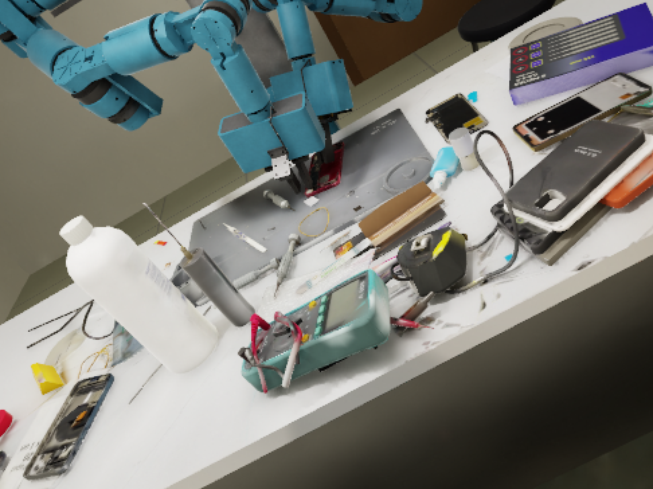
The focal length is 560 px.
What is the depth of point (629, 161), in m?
0.60
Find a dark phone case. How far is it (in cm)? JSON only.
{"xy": [569, 159], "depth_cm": 62.8}
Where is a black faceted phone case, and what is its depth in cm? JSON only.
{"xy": [534, 243], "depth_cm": 58.0}
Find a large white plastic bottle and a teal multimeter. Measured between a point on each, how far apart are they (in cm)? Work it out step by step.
Large white plastic bottle: pixel (101, 274), depth ≈ 64.1 cm
Teal multimeter: pixel (354, 316), depth ≈ 56.3 cm
Offset across the image ≈ 28.9 cm
Depth offset = 64.1 − 56.3 = 7.8 cm
Straight-line distance = √(offset across the image² + depth offset²) = √(28.9² + 7.8²) = 29.9 cm
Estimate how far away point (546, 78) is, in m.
0.81
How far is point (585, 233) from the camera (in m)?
0.59
